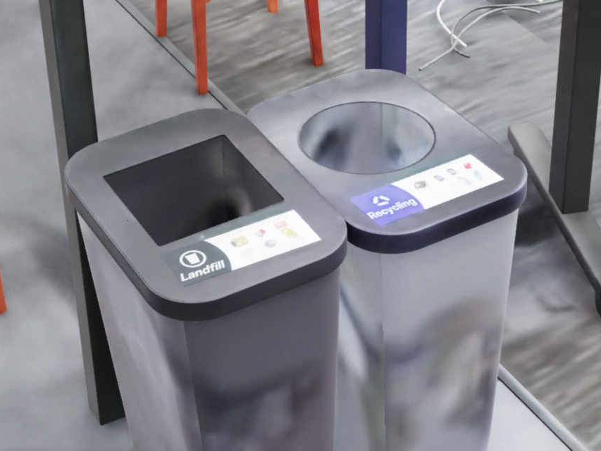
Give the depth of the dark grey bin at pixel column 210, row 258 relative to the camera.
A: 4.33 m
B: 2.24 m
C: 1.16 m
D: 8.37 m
B

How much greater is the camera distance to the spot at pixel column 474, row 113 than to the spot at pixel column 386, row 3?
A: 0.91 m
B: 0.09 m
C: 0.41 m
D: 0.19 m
A

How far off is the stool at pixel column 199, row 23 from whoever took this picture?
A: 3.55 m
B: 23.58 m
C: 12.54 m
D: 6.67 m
A

